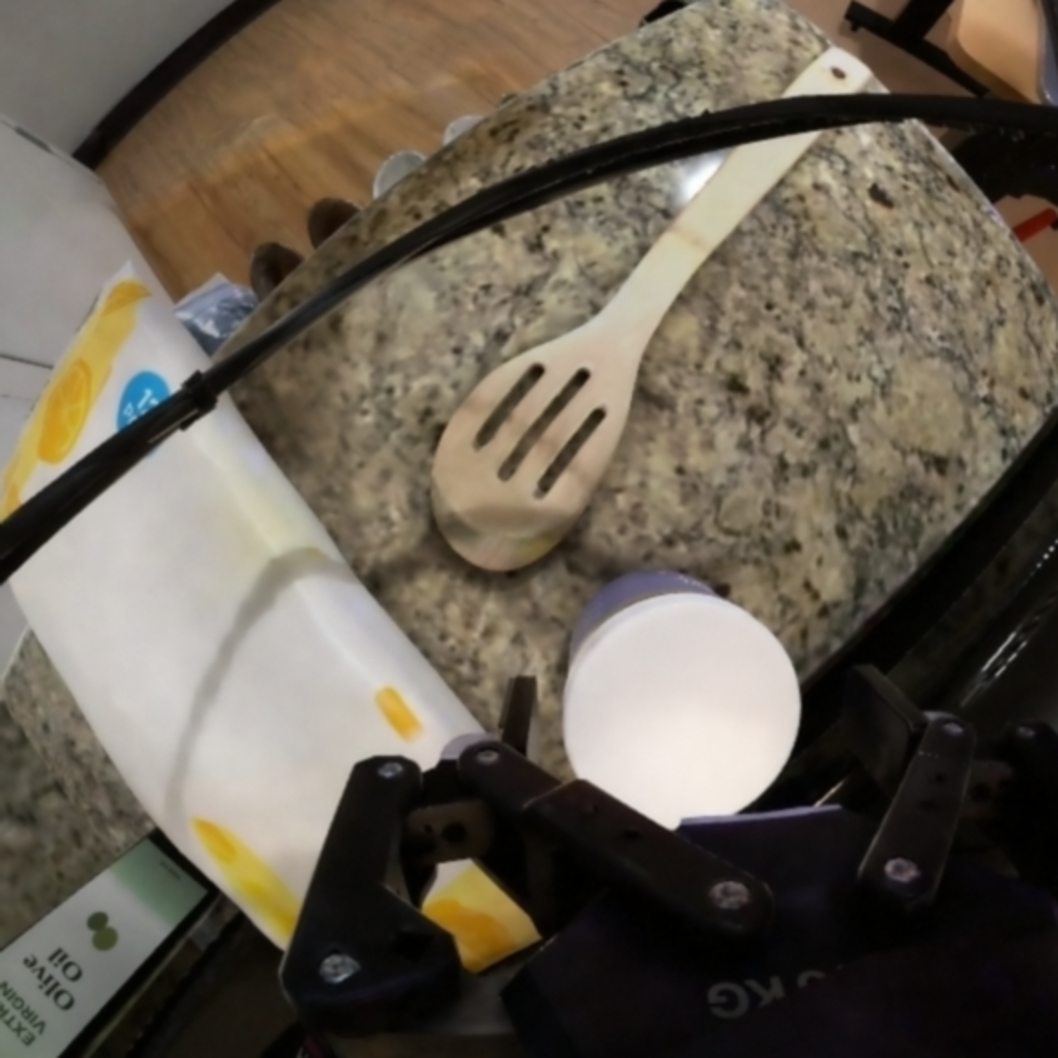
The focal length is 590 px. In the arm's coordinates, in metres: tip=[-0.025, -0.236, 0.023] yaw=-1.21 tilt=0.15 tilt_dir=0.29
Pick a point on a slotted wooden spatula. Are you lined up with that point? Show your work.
Slotted wooden spatula: pixel (510, 538)
Where the gripper would land: (659, 640)
Gap right in the picture ≈ -0.057 m
Gap up in the picture ≈ 0.042 m
Picture right, in the arm's axes = (cos(yaw), sin(yaw)) = (cos(-1.21), sin(-1.21)) = (0.353, -0.936)
Picture up, in the arm's axes = (-sin(yaw), cos(yaw)) = (0.936, 0.353)
Move = gap right × picture right + gap up × picture up = -0.057 × (0.353, -0.936) + 0.042 × (0.936, 0.353) = (0.019, 0.068) m
New position = tip + move = (-0.025, -0.236) + (0.019, 0.068) = (-0.006, -0.168) m
Length of the move = √(0.019² + 0.068²) = 0.071 m
Lined up (within 0.02 m)? 0.071 ≥ 0.02, so no
